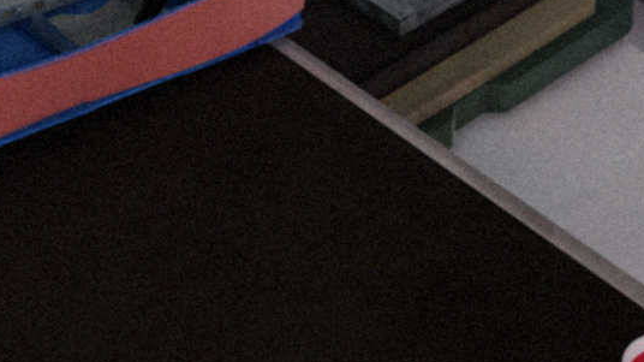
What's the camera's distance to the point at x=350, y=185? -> around 3.60m
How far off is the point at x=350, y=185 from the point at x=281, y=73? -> around 0.18m
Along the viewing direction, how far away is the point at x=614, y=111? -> around 4.05m
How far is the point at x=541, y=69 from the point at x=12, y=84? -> around 0.74m
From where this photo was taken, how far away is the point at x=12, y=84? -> around 3.52m
